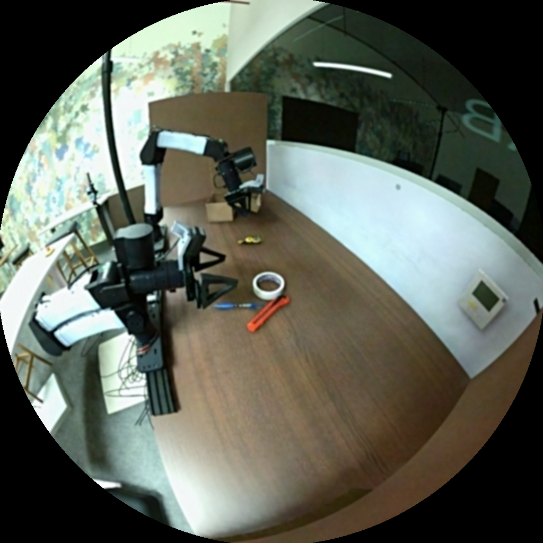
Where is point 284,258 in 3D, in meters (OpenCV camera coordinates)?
(0.048, -0.048, 0.697)

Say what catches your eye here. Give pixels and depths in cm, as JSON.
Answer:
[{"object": "tape roll", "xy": [274, 277], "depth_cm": 59.6}, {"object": "red utility knife", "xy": [263, 315], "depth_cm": 49.2}]

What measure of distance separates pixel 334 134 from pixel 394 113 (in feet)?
1.080

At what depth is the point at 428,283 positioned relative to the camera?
440 millimetres

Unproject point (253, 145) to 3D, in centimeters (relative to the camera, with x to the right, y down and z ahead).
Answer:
(-12.9, -88.9, 112.1)

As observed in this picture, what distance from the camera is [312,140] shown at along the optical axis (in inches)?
31.99

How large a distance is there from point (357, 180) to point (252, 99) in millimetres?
973

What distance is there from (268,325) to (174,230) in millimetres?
321

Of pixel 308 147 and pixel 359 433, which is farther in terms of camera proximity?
pixel 308 147

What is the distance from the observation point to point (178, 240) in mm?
407

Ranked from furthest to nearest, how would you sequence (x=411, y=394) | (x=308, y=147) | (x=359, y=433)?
(x=308, y=147)
(x=411, y=394)
(x=359, y=433)

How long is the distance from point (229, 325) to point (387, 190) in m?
0.637

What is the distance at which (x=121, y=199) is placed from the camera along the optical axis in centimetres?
37.1

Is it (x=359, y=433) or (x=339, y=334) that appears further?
(x=339, y=334)

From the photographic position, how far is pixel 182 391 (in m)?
0.327

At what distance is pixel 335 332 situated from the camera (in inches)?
18.13

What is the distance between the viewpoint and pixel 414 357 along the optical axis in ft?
1.242

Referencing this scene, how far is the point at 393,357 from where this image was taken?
390mm
